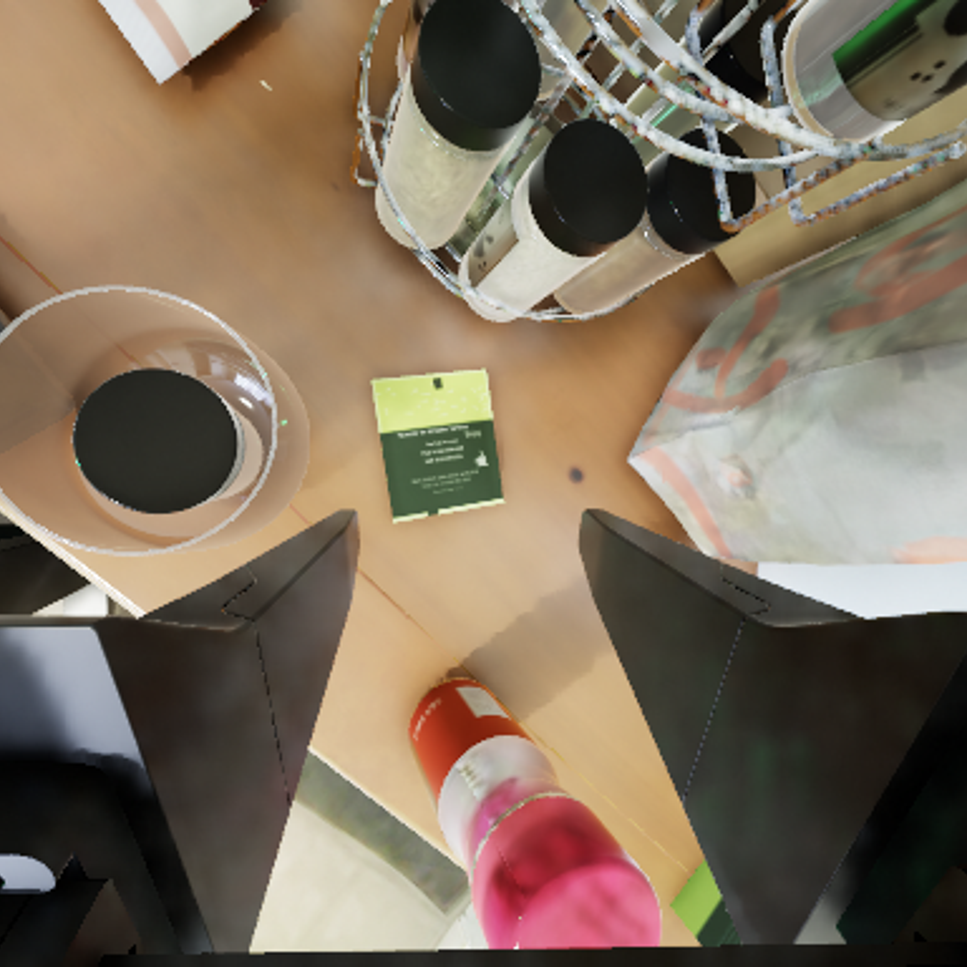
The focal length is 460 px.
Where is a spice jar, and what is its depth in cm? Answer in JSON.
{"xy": [416, 172], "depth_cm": 18.0}
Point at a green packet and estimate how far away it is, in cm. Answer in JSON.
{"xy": [454, 467], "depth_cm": 25.3}
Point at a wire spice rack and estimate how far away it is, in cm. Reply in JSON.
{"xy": [630, 8], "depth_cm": 8.7}
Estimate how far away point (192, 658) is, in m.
0.05
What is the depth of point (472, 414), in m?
0.26
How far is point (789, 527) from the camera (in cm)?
23.5
